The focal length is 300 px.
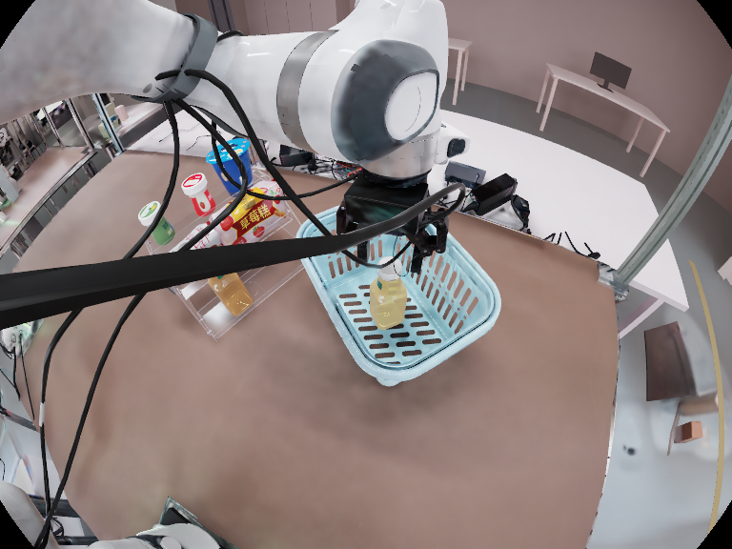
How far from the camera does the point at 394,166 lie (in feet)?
0.882

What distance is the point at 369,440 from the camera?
453mm

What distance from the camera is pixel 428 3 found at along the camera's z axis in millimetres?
151

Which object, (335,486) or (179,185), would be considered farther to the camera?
(179,185)

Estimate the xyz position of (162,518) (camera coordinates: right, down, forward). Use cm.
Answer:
(-38.6, 46.2, 32.9)

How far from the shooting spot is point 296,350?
21.96 inches

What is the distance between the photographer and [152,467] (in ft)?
1.288

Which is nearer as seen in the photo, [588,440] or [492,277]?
[588,440]

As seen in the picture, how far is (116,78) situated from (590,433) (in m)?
0.793

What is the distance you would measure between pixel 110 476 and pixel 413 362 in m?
0.694

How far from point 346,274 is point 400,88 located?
0.504 m

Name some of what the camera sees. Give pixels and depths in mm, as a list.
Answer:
- red bottle (201, 192): 531 mm
- blue basket (332, 298): 432 mm
- juice bottle (383, 298): 499 mm
- big adapter (492, 187): 813 mm

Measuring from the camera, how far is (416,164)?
0.269 m

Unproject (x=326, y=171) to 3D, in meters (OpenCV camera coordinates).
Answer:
(-0.127, -0.332, 0.906)

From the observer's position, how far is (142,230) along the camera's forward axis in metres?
0.799

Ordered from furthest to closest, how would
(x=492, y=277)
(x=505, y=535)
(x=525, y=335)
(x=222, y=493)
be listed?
(x=492, y=277), (x=525, y=335), (x=222, y=493), (x=505, y=535)

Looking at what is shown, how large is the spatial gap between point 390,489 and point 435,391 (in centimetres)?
19.5

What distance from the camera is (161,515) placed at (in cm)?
33.3
